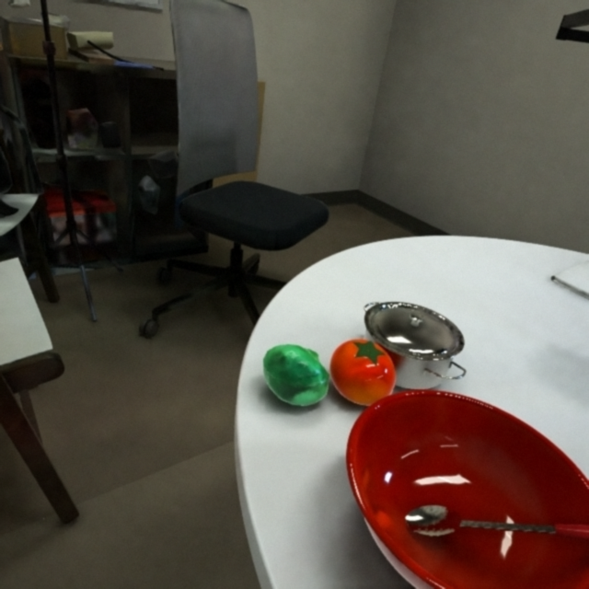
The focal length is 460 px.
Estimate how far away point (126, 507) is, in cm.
107.9
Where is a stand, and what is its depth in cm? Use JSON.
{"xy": [70, 223], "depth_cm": 167.2}
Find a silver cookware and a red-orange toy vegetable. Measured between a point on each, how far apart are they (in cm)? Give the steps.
Silver cookware: at (404, 332), depth ~ 44.1 cm
Red-orange toy vegetable: at (351, 375), depth ~ 39.7 cm
Offset across the image ~ 6.6 cm
Depth offset = 44.1 - 39.7 = 4.4 cm
Distance = sqrt(offset across the image**2 + depth offset**2) = sqrt(6.6**2 + 4.4**2) = 7.9 cm
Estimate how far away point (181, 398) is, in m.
1.407
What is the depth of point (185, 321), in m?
1.765
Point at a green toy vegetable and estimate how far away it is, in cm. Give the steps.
Position in the image: (285, 372)
Edges: (264, 375), (329, 375)
Apparent size = 329 - 264 = 65 px
Real size ~ 5.7 cm
Distance from the camera = focal length * real size / apparent size = 460 * 5.7 / 65 = 40.3 cm
